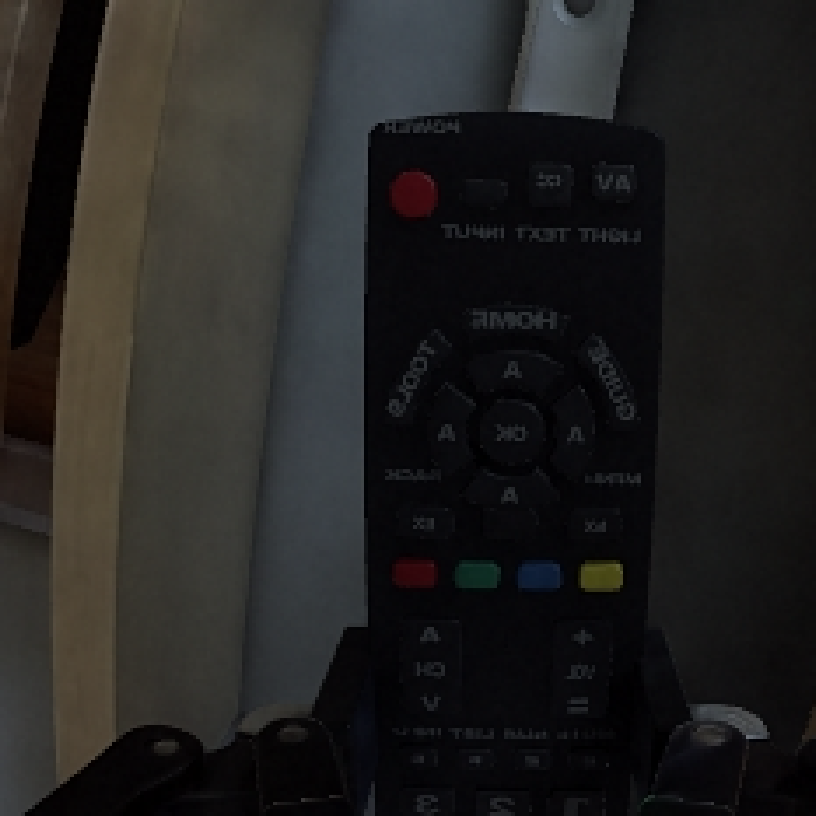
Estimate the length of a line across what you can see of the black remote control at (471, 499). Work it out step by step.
Real size ≈ 4.8 cm
Endpoints: (365, 499), (654, 499)
Size in the image = 654 - 365 = 289 px
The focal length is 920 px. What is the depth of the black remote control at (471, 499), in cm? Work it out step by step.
Distance from the camera = focal length × real size / size in the image = 920 × 4.8 / 289 = 15.3 cm
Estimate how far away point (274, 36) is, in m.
0.35
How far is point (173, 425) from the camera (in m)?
0.32
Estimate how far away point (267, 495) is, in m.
0.46
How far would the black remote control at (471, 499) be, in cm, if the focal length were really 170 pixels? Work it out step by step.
Distance from the camera = focal length × real size / size in the image = 170 × 4.8 / 289 = 2.8 cm
